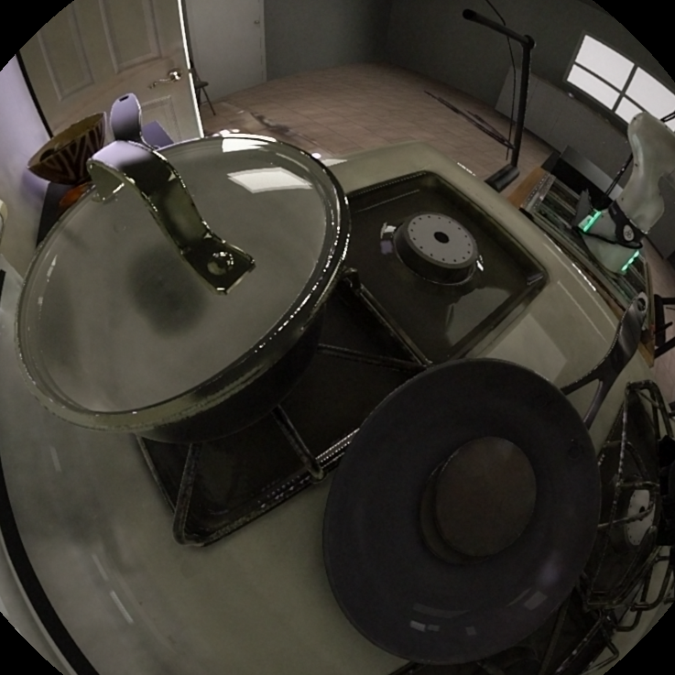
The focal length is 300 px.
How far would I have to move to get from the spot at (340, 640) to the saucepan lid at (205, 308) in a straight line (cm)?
22.5
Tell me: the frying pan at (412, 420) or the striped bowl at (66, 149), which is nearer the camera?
frying pan
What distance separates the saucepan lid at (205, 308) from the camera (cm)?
8.3
